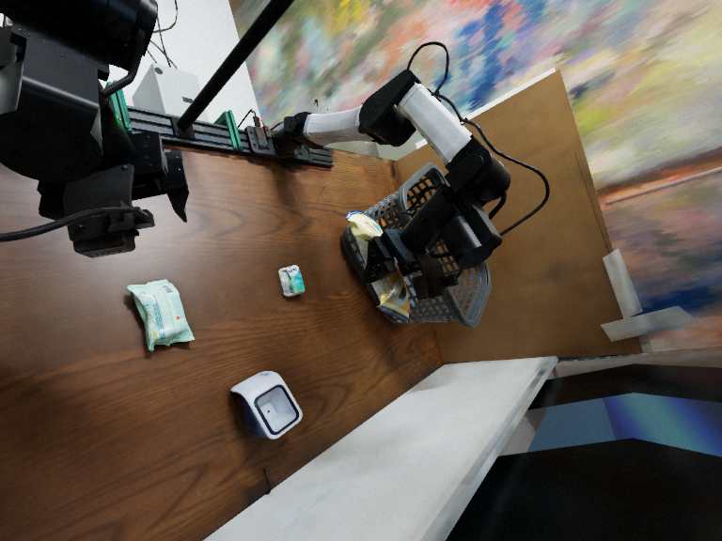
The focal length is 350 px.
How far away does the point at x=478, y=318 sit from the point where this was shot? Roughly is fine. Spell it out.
thirty-nine inches
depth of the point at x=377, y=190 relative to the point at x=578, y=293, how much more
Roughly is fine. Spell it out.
ten inches
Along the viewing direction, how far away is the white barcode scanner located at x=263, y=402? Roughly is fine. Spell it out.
twenty-eight inches
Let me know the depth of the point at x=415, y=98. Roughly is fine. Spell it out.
twenty-three inches
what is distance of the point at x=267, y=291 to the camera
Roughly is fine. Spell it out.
thirty-two inches
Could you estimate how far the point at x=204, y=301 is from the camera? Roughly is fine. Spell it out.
twenty-eight inches
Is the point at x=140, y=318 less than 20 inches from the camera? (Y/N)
N
